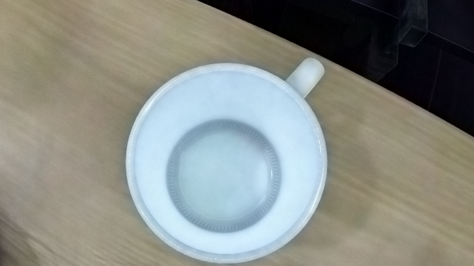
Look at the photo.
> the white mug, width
I'd say 0.078 meters.
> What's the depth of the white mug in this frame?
0.212 meters or so.
